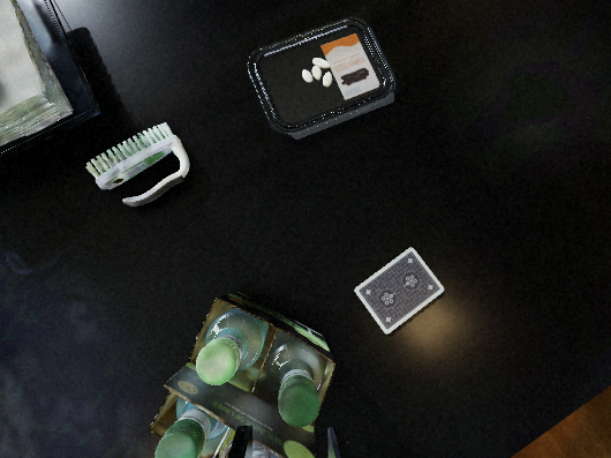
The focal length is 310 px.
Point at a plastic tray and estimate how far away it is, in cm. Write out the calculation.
Location: (362, 61)
Opposite edges: (259, 100), (382, 52)
Size in pixels = sqrt((382 - 259)**2 + (100 - 52)**2) = 132 px
True size ~ 17.6 cm
Distance = focal length * true size / size in pixels = 310 * 17.6 / 132 = 41.3 cm
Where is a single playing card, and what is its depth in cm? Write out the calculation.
Location: (391, 292)
Opposite edges: (370, 312), (428, 268)
Size in pixels = sqrt((428 - 370)**2 + (312 - 268)**2) = 73 px
True size ~ 8.8 cm
Distance = focal length * true size / size in pixels = 310 * 8.8 / 73 = 37.4 cm
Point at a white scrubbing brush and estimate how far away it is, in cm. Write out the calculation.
Location: (118, 171)
Opposite edges: (106, 189), (182, 145)
Size in pixels = sqrt((182 - 106)**2 + (189 - 145)**2) = 88 px
True size ~ 10.2 cm
Distance = focal length * true size / size in pixels = 310 * 10.2 / 88 = 35.9 cm
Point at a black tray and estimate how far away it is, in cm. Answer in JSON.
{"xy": [77, 87], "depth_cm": 35.6}
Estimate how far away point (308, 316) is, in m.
0.357
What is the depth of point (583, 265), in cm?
37.0
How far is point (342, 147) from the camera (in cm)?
39.0
